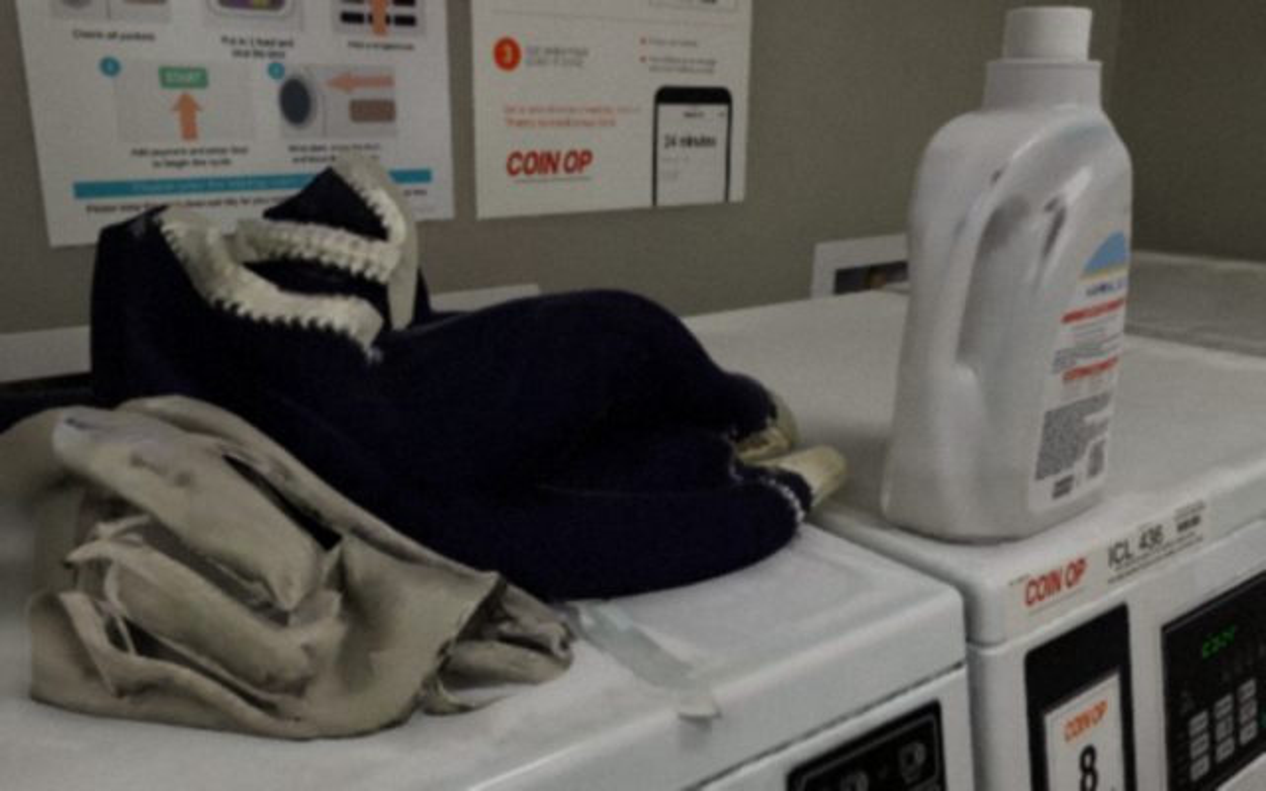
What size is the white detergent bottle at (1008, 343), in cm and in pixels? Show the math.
True size ~ 27.2 cm
Endpoints: (989, 541), (1036, 59)
Apparent size = sqrt((1036 - 989)**2 + (541 - 59)**2) = 484 px
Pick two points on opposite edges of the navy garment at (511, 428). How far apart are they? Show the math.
True size ~ 39.9 cm
Endpoints: (95, 258), (789, 542)
Apparent size = sqrt((789 - 95)**2 + (542 - 258)**2) = 750 px
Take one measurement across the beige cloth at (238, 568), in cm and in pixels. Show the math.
True size ~ 25.4 cm
Endpoints: (35, 543), (549, 608)
Apparent size = sqrt((549 - 35)**2 + (608 - 543)**2) = 518 px
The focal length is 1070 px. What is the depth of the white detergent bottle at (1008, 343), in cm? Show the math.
Distance from the camera = focal length * true size / apparent size = 1070 * 27.2 / 484 = 60.1 cm
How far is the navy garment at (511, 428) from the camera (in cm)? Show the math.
Distance from the camera = focal length * true size / apparent size = 1070 * 39.9 / 750 = 56.9 cm
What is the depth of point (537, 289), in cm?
128.0
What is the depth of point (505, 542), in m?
0.514
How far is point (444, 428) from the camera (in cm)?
52.3
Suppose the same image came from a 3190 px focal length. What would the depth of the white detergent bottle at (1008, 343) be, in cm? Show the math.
Distance from the camera = focal length * true size / apparent size = 3190 * 27.2 / 484 = 179.3 cm
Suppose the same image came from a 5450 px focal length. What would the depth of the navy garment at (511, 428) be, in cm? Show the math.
Distance from the camera = focal length * true size / apparent size = 5450 * 39.9 / 750 = 289.9 cm
